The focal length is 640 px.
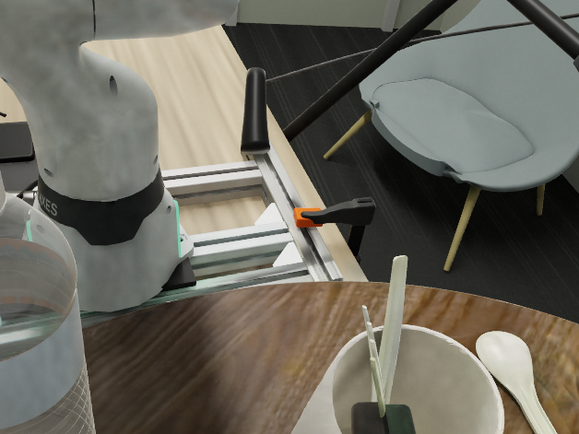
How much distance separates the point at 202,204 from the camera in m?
0.890

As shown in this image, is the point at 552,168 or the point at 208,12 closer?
the point at 208,12

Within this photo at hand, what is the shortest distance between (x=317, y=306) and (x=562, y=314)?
66.22 inches

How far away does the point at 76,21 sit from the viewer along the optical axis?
1.601ft

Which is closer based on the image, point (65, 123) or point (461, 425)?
point (461, 425)

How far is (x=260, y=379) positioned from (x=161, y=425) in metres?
0.064

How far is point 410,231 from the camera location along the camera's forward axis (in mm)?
2098

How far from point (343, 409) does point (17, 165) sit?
0.636 meters

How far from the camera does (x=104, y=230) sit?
2.057 feet

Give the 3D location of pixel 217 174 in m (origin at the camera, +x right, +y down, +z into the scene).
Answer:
(-0.097, -0.057, 0.881)

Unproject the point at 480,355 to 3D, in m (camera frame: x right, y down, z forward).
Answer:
(0.129, 0.093, 0.425)

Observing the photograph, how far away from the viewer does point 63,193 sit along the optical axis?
0.603 m

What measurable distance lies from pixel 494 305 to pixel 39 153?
0.412 m

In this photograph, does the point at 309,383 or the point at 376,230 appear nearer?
the point at 309,383

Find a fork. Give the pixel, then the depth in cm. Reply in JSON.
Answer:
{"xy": [375, 369], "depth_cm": 12.8}

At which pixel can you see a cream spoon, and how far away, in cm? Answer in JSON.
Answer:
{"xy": [515, 364], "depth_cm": 41.5}

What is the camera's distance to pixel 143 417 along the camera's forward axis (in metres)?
0.370

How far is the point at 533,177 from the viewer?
6.057 ft

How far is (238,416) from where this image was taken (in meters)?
0.377
